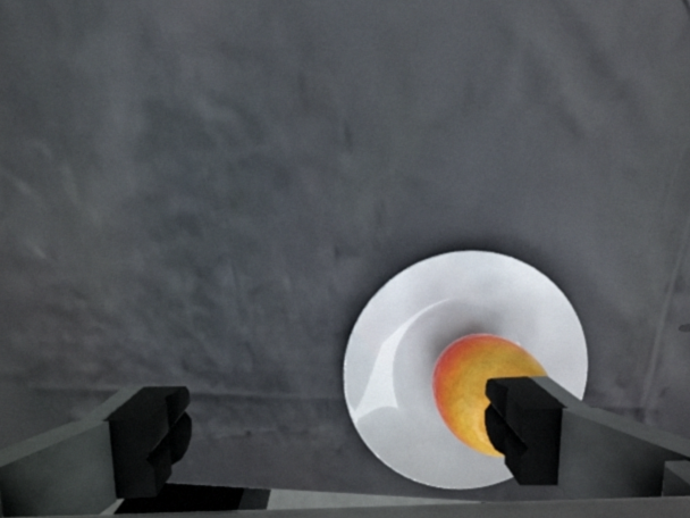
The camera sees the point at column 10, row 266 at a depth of 0.226 meters.
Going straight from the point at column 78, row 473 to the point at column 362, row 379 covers 0.186 meters.
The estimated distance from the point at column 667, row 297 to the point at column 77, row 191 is 0.436 meters.
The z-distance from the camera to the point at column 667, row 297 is 0.246 meters.
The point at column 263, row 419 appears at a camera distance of 0.244 meters.
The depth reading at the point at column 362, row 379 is 0.231 meters.
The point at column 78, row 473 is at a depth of 0.062 meters.
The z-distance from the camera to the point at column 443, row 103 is 0.226 meters.
